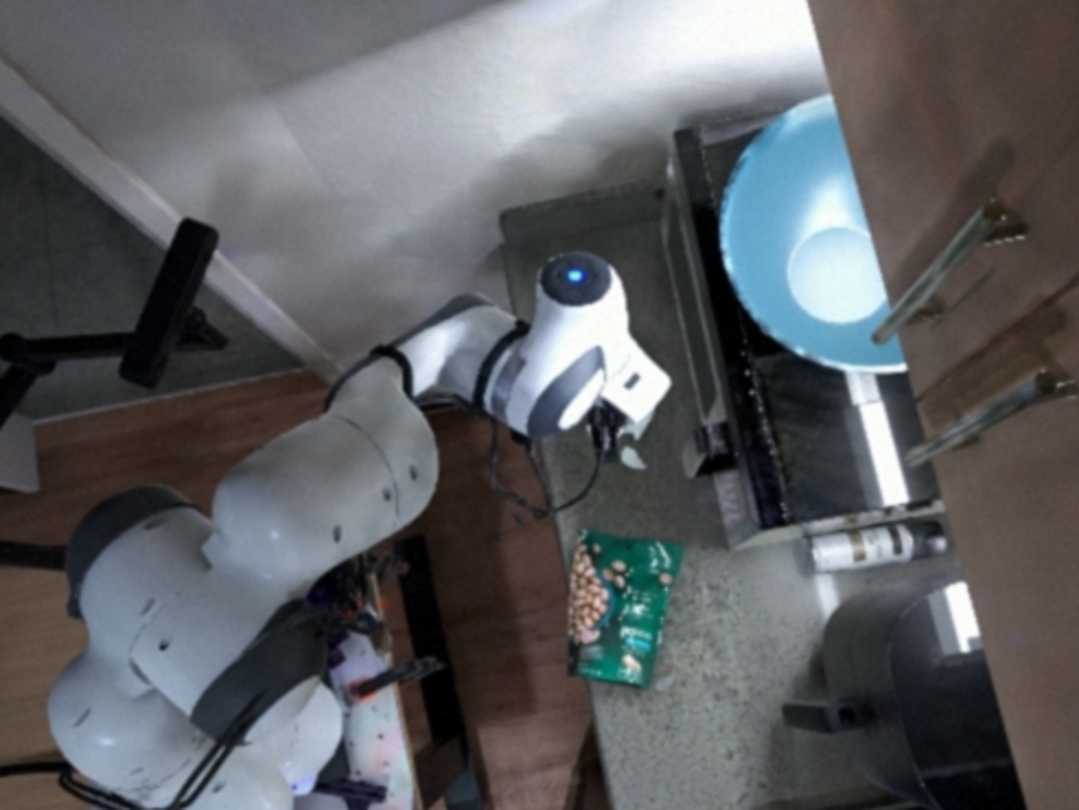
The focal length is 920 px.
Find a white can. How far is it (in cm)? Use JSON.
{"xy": [854, 546], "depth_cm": 120.2}
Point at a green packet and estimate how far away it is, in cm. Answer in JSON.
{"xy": [644, 576], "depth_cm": 126.3}
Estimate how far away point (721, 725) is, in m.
1.23
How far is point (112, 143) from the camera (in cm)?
95.4
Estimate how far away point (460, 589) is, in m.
2.16
